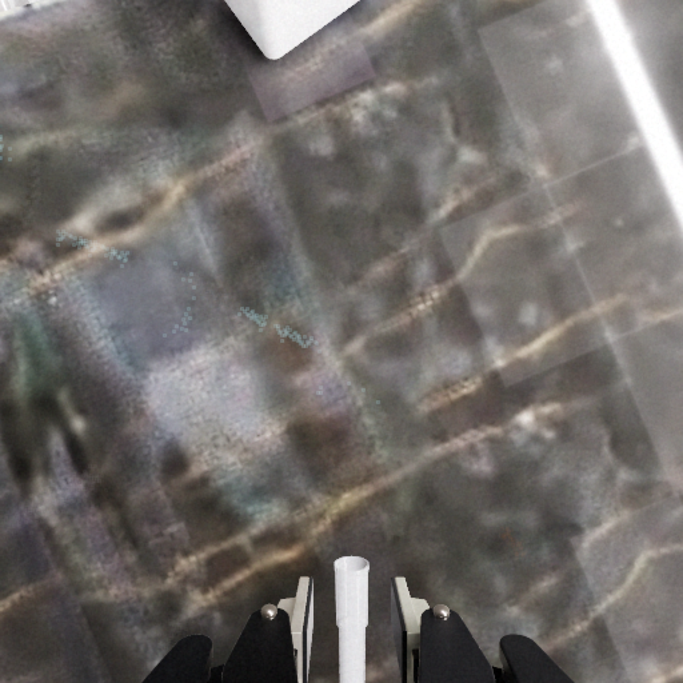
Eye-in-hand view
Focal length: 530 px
Relative to the jaws and in their own frame, the spot at [62, 219] is 0.12 m left, 0.15 m up and 0.02 m forward.
With respect to the fingers, the spot at [12, 134] is located on the left.
The arm's lateral step to align the jaws with the spot at [147, 118] is 0.08 m left.
To face the spot at [147, 118] head-on, the arm should shift in its camera frame up.
For the fingertips to be even with the spot at [147, 118], the arm must advance 0.02 m.
